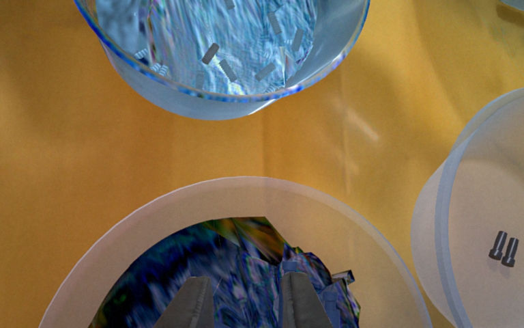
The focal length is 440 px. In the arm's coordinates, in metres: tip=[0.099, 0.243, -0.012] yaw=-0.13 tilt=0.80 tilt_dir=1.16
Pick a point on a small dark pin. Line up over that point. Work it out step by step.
Small dark pin: at (509, 262)
Where the gripper would land: (198, 271)
Gap right in the image ≈ 0.178 m
Gap up in the image ≈ 0.000 m
Image right, in the arm's axes = (cos(yaw), sin(yaw)) = (cos(-0.13), sin(-0.13)) = (0.992, -0.130)
Image up, in the arm's axes = (-sin(yaw), cos(yaw)) = (0.130, 0.992)
Move = gap right · image right + gap up · image up = 0.178 · (0.992, -0.130) + 0.000 · (0.130, 0.992) = (0.177, -0.023) m
Target = tip + move = (0.099, 0.243) + (0.177, -0.023) = (0.276, 0.220) m
Distance to move = √(0.177² + (-0.023)²) = 0.178 m
Lined up already (within 0.02 m)? 0.178 ≥ 0.02, so no
